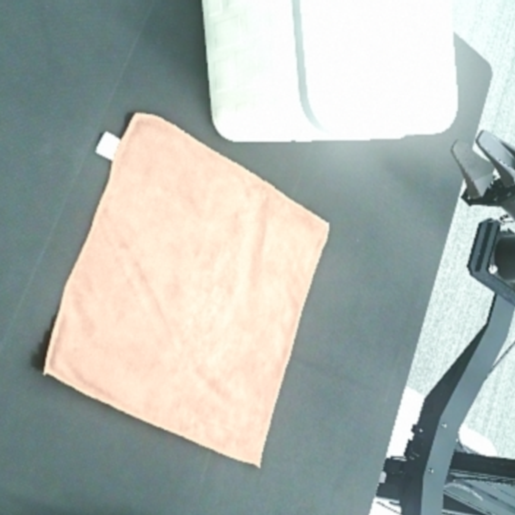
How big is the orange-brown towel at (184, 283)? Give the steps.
Physical size: about 34.2 cm
Opposite edges: (145, 421), (222, 156)
Size in pixels = sqrt((222 - 145)^2 + (421 - 156)^2) = 276 px
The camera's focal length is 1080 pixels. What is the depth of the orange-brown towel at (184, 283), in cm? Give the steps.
Depth = focal length * physical size / size in pixels = 1080 * 34.2 / 276 = 133.8 cm
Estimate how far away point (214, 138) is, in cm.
136.1
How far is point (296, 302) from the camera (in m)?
1.440
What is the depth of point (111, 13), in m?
1.267
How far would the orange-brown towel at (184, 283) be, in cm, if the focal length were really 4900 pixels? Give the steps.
Depth = focal length * physical size / size in pixels = 4900 * 34.2 / 276 = 607.2 cm
